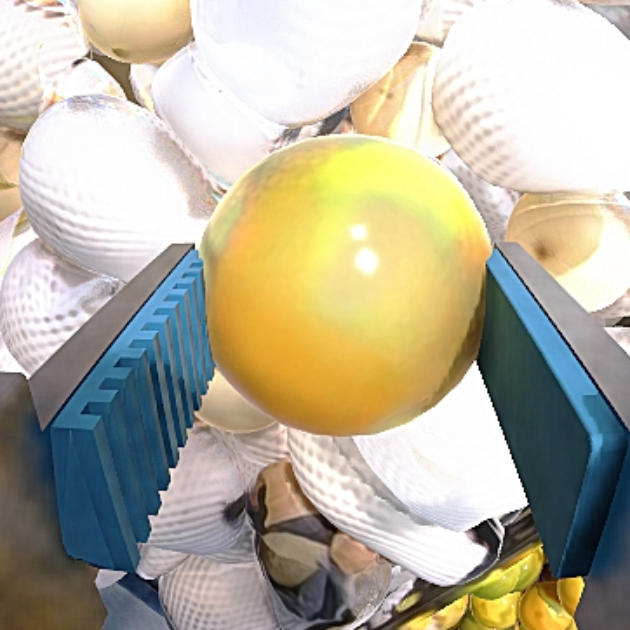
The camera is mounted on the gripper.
Query: What's the depth of the point at column 154, row 122 in this frame?
Result: 27.2cm
Query: What's the depth of the small orange mandarin @ column 376, row 268 in this frame?
Result: 6.9cm
Query: What's the depth of the point at column 392, row 101 in this frame?
Result: 29.1cm
